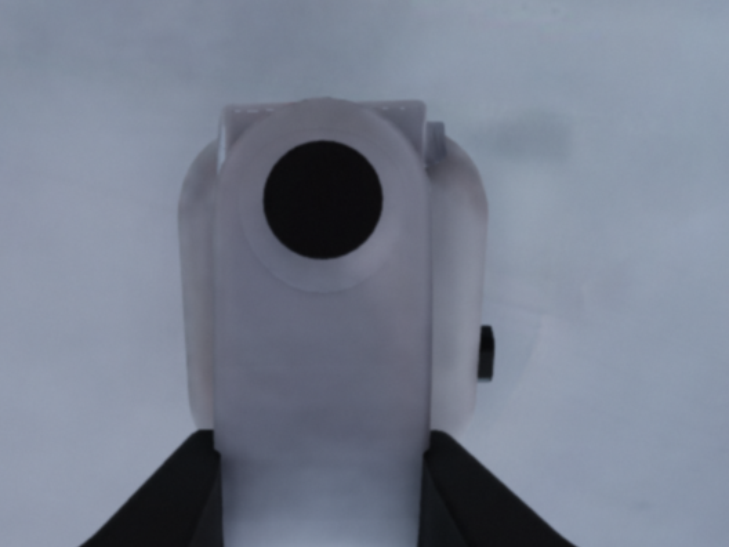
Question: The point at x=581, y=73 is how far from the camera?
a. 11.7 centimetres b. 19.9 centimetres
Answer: b

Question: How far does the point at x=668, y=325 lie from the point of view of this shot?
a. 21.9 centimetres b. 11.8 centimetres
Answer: a

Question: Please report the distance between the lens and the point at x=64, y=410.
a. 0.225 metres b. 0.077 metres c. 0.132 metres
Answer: a

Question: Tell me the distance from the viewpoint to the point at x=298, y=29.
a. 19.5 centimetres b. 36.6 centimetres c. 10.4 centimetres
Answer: a

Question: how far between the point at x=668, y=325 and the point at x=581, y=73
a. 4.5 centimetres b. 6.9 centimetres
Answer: a

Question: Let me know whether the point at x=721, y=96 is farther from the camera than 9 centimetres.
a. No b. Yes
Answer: b

